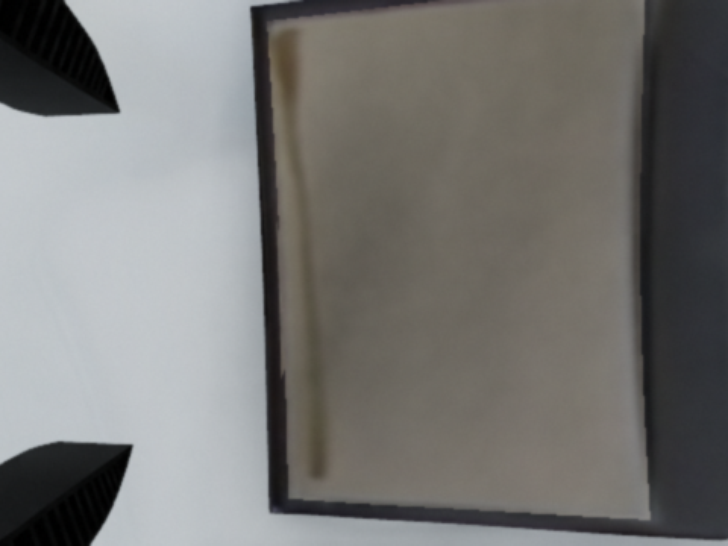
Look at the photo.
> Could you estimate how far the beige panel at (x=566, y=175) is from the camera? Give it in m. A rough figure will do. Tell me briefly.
About 0.19 m.
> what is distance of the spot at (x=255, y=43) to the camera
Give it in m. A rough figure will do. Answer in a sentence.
It's about 0.19 m away.
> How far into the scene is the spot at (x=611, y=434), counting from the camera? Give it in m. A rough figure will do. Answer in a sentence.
That's 0.19 m.
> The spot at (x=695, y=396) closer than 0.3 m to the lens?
yep
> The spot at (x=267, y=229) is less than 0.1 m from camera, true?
nope
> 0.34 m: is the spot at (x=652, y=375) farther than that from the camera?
nope
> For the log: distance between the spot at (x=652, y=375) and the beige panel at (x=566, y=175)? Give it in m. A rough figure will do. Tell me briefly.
Straight line: 0.07 m.
